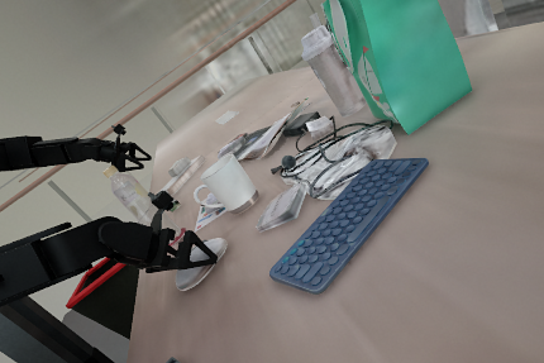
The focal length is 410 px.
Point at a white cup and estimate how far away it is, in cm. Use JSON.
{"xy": [223, 182], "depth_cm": 85.5}
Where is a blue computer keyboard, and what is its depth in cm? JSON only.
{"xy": [366, 191], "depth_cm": 61.6}
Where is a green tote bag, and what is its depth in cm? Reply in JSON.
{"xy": [405, 36], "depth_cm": 66.5}
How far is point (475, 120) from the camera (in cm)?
62.8
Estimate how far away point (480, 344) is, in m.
0.33
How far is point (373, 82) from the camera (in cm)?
72.0
